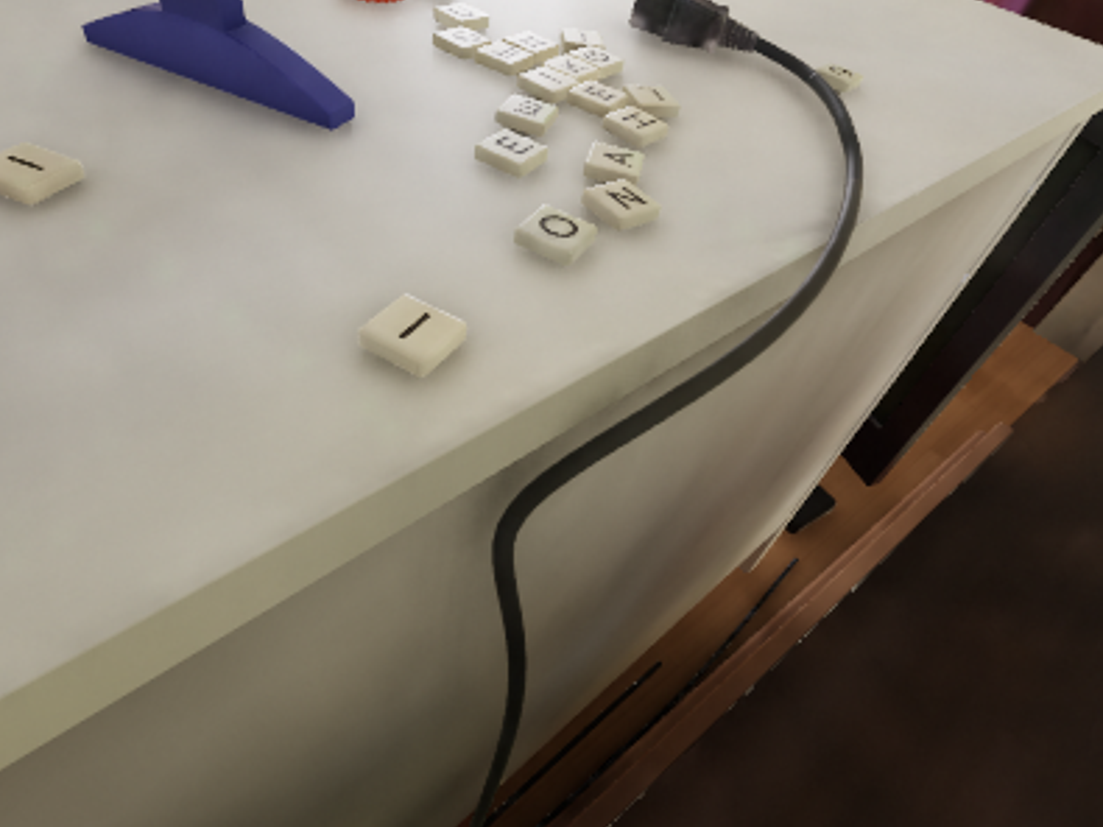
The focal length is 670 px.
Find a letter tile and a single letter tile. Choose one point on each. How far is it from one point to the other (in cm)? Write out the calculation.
Letter tile: at (540, 227), depth ≈ 19.2 cm
Single letter tile: at (32, 180), depth ≈ 17.1 cm
Gap in the image plane ≈ 13.0 cm
Depth gap = 19.2 − 17.1 = 2.1 cm
Total distance = √(gap in the image plane² + depth gap²) = √(13.0² + 2.1²) = 13.2 cm
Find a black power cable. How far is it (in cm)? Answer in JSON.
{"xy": [696, 23], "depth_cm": 32.2}
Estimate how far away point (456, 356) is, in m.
0.159
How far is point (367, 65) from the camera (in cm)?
26.1
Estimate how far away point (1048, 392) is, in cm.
125.4
